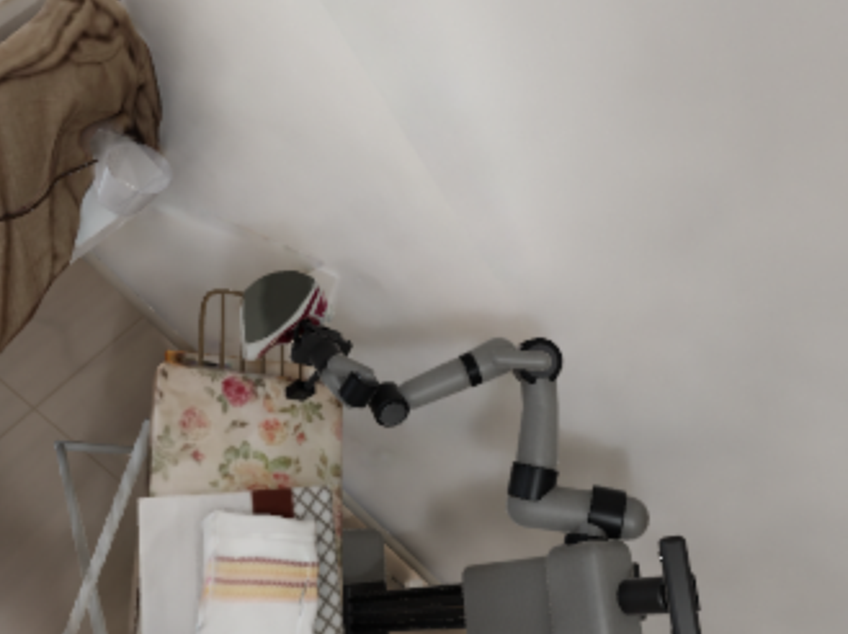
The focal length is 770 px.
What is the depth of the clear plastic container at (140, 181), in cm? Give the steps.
True size ≈ 13.3 cm
Opposite edges: (103, 203), (154, 152)
Apparent size = √((154 - 103)² + (203 - 152)²) = 72 px
Distance = focal length × true size / apparent size = 770 × 13.3 / 72 = 142.2 cm
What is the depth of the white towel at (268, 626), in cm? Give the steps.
True size ≈ 19.8 cm
Opposite edges: (198, 620), (314, 630)
Apparent size = √((314 - 198)² + (630 - 620)²) = 116 px
Distance = focal length × true size / apparent size = 770 × 19.8 / 116 = 131.4 cm
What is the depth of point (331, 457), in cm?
150.5
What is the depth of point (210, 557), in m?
1.276
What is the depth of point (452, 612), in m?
1.794
